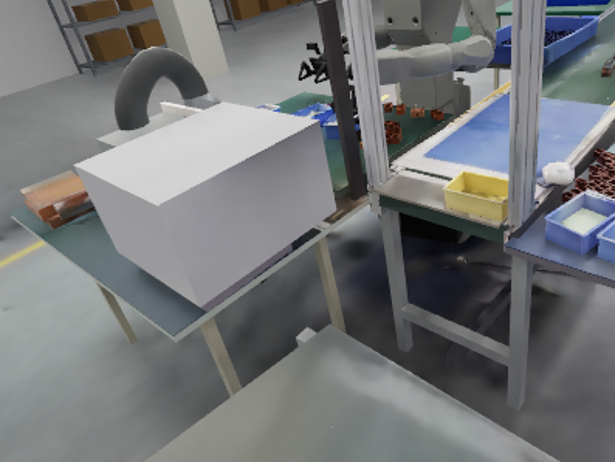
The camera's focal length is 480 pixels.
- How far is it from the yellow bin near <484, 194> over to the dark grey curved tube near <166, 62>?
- I'd say 0.91 m.
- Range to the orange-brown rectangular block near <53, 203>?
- I'd estimate 1.51 m.
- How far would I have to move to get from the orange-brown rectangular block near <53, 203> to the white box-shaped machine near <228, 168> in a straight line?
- It comes to 0.89 m.
